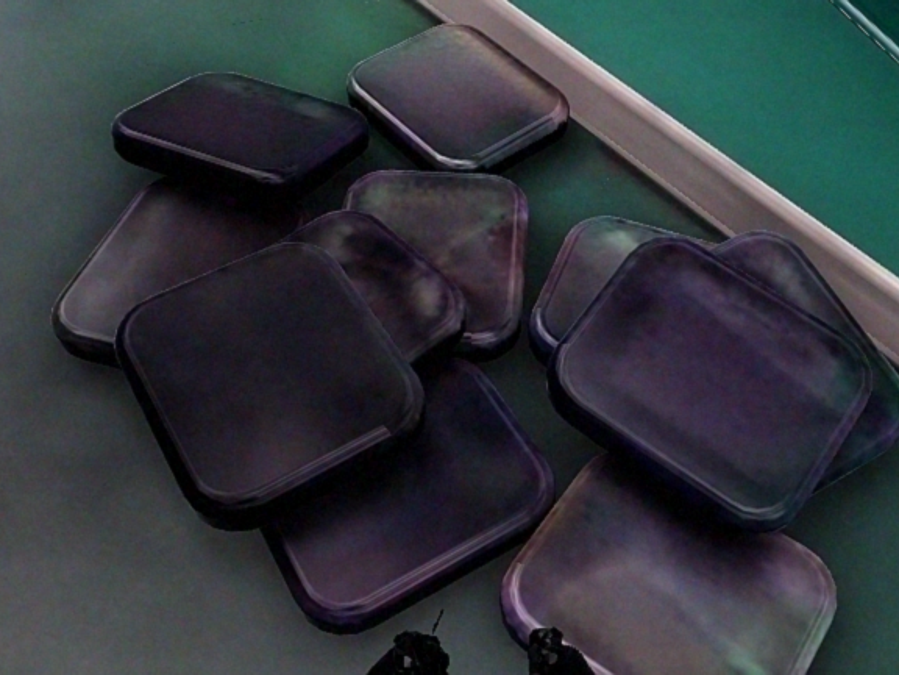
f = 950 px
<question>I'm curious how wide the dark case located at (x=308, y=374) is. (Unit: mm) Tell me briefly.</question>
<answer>Around 37 mm, I'd say.</answer>
